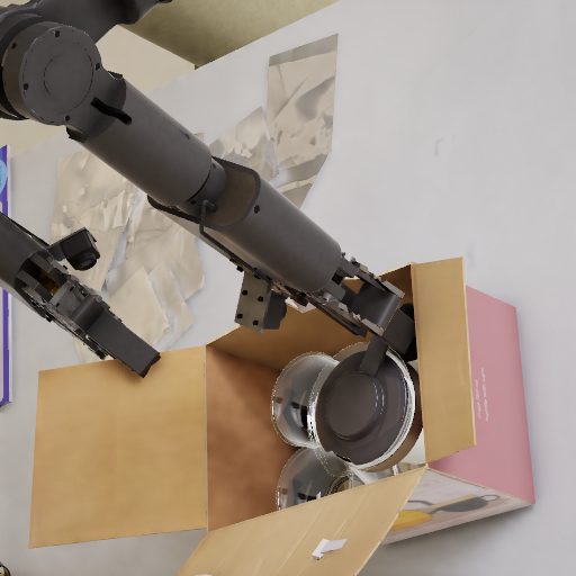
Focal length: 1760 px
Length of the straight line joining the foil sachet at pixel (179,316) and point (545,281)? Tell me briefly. A string stretched from the foil sachet at pixel (179,316) to point (545,281) would measure 39 centimetres.
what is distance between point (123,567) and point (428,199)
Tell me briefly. The distance from point (123,567) to point (428,199) is 42 centimetres.
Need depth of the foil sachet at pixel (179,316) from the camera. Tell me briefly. In camera coordinates, the foil sachet at pixel (179,316) has a depth of 157 centimetres.
